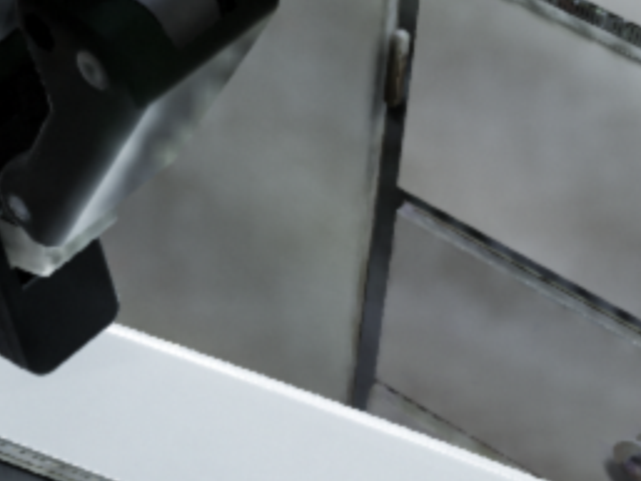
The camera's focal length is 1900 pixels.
nearer to lens (the surface at (x=56, y=163) / the surface at (x=602, y=233)):
The surface at (x=56, y=163)
depth of the surface at (x=380, y=375):
1.345 meters
the surface at (x=377, y=145) or the surface at (x=93, y=203) farther away:
The surface at (x=377, y=145)
camera-nearest of the surface at (x=13, y=312) and the surface at (x=330, y=215):
The surface at (x=13, y=312)
distance from the surface at (x=56, y=163) to the surface at (x=13, y=312):
0.058 meters
the surface at (x=377, y=145) ↔ the surface at (x=330, y=215) distance:
0.085 meters
